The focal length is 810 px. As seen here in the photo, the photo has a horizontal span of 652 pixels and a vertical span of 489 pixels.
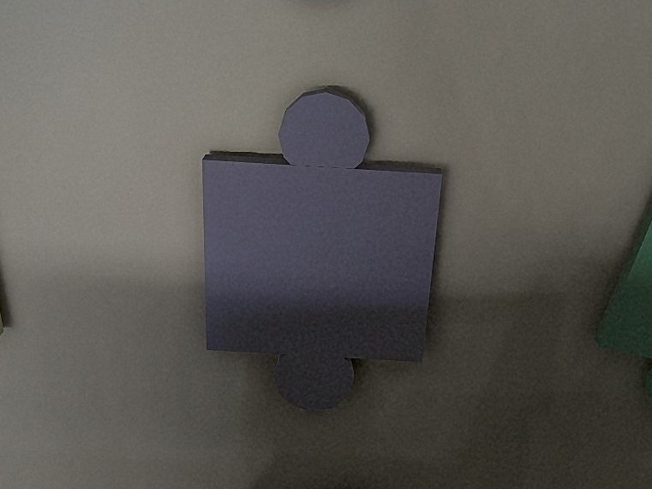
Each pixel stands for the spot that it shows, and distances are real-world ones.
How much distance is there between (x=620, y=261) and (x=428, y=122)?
0.026m

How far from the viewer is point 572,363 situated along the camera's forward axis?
9.2 centimetres

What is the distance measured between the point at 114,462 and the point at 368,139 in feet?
0.171

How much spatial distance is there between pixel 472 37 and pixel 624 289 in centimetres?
3.1

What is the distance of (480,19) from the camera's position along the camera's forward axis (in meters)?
0.077

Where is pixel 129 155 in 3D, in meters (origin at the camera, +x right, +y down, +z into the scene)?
(-0.020, -0.009, 0.085)

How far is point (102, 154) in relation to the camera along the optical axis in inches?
3.33

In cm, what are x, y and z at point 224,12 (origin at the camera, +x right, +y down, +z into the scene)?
(-1.0, -2.2, 7.8)

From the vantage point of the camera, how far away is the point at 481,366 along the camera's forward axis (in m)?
0.093

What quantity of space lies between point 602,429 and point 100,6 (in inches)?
2.86

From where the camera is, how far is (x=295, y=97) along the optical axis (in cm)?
8.1

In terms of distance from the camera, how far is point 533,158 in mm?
82

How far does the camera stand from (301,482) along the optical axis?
0.330 feet

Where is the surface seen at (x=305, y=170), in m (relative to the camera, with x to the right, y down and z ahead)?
(-0.002, -0.007, 0.081)

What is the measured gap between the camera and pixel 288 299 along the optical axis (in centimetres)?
8.7

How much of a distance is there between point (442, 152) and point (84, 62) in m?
0.037

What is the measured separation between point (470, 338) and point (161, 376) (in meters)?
0.036

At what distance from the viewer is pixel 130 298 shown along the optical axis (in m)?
0.091
